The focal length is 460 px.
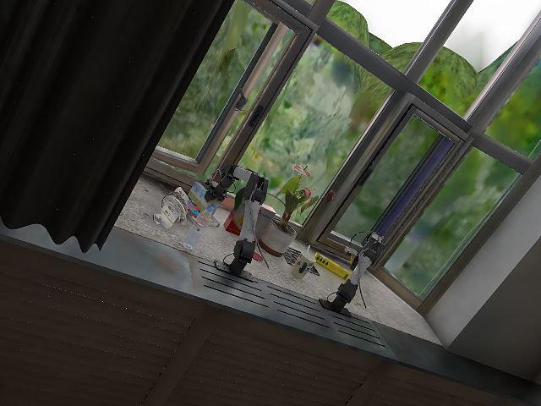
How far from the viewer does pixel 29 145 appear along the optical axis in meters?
1.334

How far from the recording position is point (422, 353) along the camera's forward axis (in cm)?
250.1

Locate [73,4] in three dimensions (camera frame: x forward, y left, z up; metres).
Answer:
(1.178, 0.508, 0.512)

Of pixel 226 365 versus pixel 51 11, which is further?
pixel 226 365

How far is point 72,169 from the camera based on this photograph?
1405 millimetres

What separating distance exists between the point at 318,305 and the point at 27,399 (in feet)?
4.293

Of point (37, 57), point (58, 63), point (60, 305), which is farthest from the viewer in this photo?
point (60, 305)

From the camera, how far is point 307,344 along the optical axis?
203.2 cm

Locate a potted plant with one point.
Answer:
[270,244]

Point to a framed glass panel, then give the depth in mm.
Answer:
(424, 143), 2856 mm

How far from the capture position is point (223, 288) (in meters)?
1.900

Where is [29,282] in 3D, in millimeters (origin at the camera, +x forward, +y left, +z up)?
(1545, 818, -271)

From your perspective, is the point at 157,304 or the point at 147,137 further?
the point at 157,304

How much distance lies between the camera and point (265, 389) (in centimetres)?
209.9

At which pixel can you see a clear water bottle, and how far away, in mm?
(203, 223), 1984 mm

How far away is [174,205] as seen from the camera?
214.4cm

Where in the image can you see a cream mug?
(297, 271)

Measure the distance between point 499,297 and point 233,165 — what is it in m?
1.737

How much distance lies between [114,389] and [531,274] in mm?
2328

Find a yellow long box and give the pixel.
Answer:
[324, 264]

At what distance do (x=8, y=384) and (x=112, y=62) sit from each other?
4.117 feet

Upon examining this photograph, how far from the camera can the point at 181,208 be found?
2222 mm
